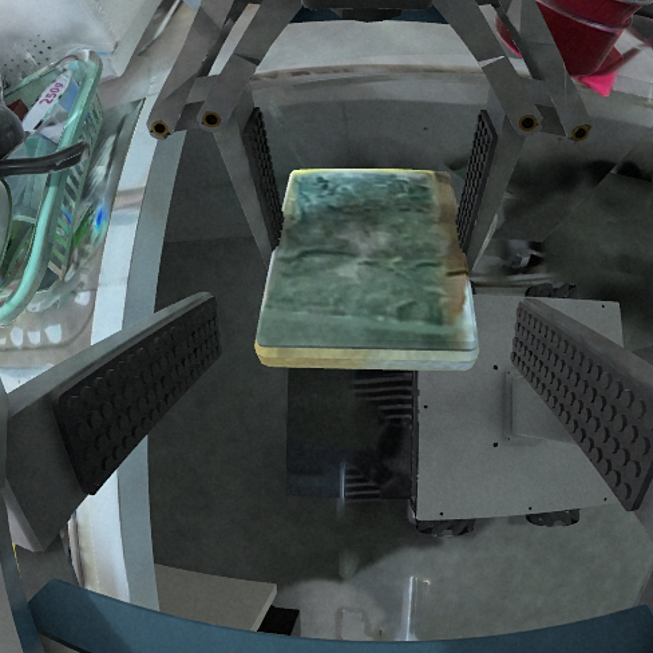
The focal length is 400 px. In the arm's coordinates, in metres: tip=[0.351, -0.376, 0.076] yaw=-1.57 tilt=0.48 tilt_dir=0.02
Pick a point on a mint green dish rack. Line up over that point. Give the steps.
Mint green dish rack: pixel (36, 266)
Spot straight below the gripper: (367, 321)
Error right in the image ≈ -0.306 m
Error up in the image ≈ 0.074 m
Image right, in the arm's axes = (cos(yaw), sin(yaw)) = (cos(-1.57), sin(-1.57)) = (0.001, -1.000)
Image up, in the arm's axes = (-sin(yaw), cos(yaw)) = (1.000, 0.001)
Move = error right * image right + error up * image up = -0.306 * (0.001, -1.000) + 0.074 * (1.000, 0.001) = (0.074, 0.306) m
New position = tip + move = (0.351, -0.376) + (0.074, 0.306) = (0.425, -0.070) m
Length of the move = sqrt(0.074^2 + 0.306^2) = 0.315 m
Lined up already (within 0.02 m)? 0.315 >= 0.02, so no
